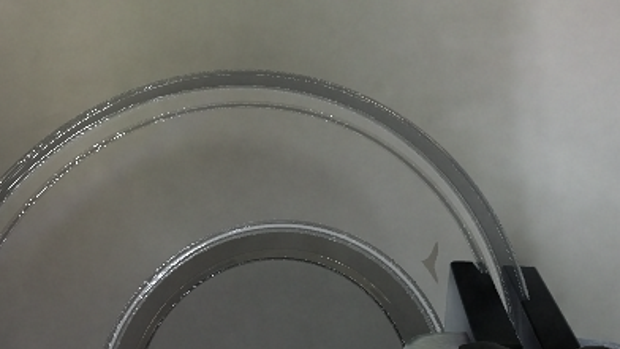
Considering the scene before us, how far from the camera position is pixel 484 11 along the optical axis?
0.263 m

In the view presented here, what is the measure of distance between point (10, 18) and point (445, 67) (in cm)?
15.7

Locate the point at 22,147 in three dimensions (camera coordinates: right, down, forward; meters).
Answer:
(-0.095, -0.009, 0.266)

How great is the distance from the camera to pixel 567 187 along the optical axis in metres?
0.236

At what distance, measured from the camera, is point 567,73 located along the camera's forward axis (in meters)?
0.250

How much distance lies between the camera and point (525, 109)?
24.7cm

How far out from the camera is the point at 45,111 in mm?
271

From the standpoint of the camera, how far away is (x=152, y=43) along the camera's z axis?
276 mm

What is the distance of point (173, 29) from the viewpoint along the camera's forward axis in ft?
0.909

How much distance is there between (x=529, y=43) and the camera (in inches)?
10.08

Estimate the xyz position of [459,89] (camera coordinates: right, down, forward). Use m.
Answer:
(0.047, -0.027, 0.253)

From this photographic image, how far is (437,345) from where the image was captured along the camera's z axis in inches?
5.38

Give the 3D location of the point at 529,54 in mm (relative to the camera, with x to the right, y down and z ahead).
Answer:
(70, -39, 255)
